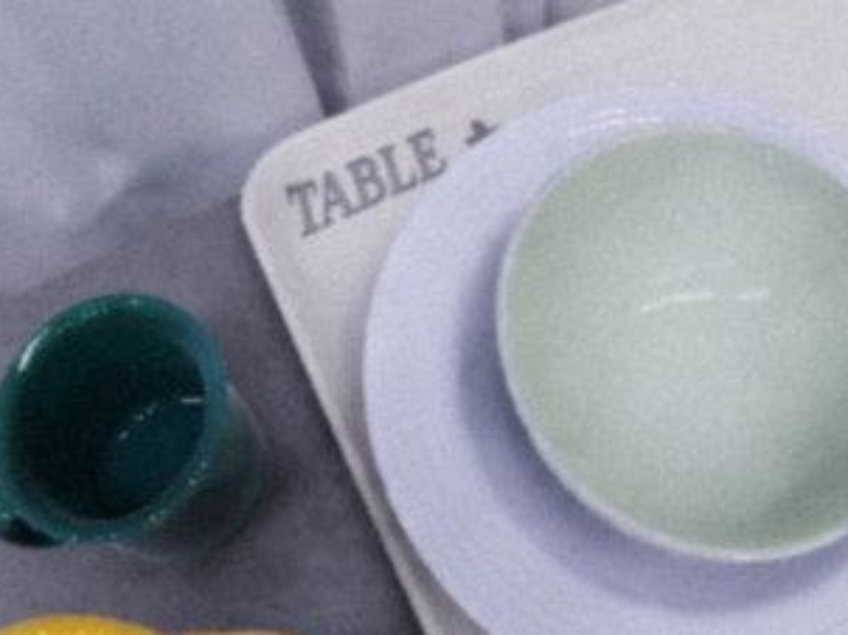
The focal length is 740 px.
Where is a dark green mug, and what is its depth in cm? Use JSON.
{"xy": [105, 448], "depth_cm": 27.3}
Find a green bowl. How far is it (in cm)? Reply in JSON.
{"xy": [672, 282], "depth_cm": 24.8}
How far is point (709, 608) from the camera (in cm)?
18.3
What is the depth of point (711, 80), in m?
0.31
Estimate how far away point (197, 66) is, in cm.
30.2
